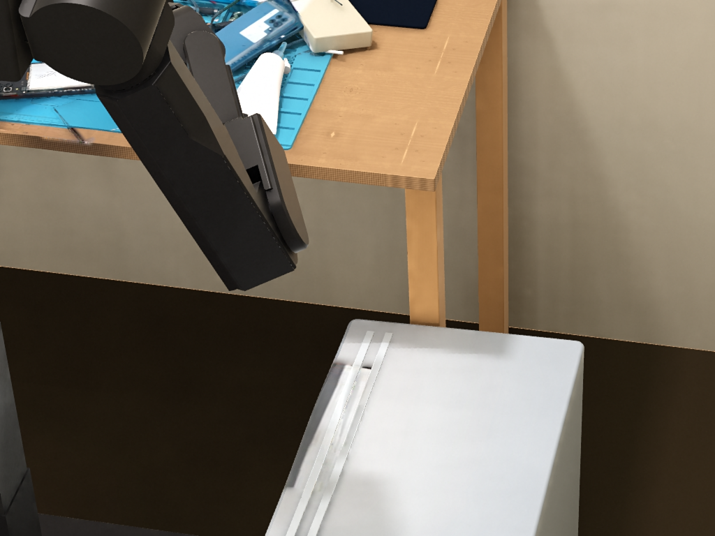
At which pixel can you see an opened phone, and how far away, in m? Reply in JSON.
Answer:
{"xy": [52, 92], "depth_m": 3.101}

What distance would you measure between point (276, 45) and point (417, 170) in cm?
34.1

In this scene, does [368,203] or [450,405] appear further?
[368,203]

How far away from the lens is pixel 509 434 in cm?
296.3

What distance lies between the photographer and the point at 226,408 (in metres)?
3.677

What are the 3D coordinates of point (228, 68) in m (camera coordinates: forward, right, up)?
(2.758, -0.149, 0.230)

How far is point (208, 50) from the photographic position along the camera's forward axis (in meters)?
2.760

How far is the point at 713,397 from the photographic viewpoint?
3.648m

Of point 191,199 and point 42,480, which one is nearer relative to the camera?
point 191,199

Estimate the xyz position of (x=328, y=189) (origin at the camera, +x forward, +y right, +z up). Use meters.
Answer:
(3.708, -0.045, 0.122)

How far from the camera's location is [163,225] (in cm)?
383.4

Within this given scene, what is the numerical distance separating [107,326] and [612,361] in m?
0.811

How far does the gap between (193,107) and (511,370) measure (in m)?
0.760

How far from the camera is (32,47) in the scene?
2385 mm

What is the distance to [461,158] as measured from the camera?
3.610 meters

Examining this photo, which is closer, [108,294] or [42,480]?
[42,480]

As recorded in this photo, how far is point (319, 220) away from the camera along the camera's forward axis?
3.751 meters

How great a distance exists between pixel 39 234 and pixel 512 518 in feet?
4.344

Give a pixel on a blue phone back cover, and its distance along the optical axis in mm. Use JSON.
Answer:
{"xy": [237, 34], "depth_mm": 3158}
